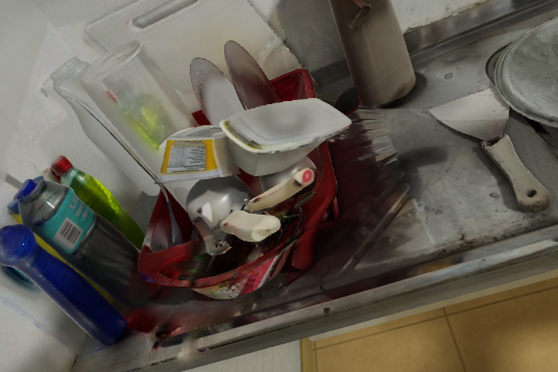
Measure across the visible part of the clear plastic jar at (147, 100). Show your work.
Physical span ≈ 9.7 cm
Edge pixels: (115, 127), (170, 83)
Span in the image = √((170 − 115)² + (127 − 83)²) = 70 px
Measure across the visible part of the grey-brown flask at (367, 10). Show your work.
Physical span ≈ 9.4 cm
Edge pixels: (335, 20), (391, 3)
Span in the image = √((391 − 335)² + (20 − 3)²) = 59 px
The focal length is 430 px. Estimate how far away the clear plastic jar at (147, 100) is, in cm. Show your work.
Depth = focal length × physical span / span in the image = 430 × 9.7 / 70 = 59.6 cm
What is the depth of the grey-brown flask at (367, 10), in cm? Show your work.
Depth = focal length × physical span / span in the image = 430 × 9.4 / 59 = 68.5 cm
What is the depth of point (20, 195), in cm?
50.3
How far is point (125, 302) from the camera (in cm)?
61.1
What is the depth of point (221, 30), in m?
0.81
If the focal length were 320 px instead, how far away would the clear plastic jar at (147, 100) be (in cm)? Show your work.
Depth = focal length × physical span / span in the image = 320 × 9.7 / 70 = 44.3 cm
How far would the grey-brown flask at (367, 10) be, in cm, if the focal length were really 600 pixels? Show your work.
Depth = focal length × physical span / span in the image = 600 × 9.4 / 59 = 95.6 cm
